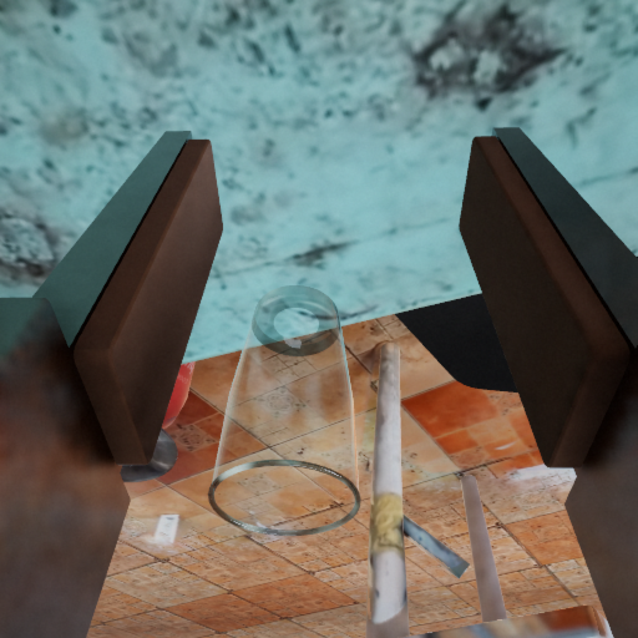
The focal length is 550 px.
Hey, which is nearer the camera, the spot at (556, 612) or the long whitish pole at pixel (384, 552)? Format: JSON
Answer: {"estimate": "spot at (556, 612)"}
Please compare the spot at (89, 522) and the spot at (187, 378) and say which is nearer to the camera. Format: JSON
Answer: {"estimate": "spot at (89, 522)"}
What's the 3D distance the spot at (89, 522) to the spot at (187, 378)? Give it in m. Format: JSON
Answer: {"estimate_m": 0.941}
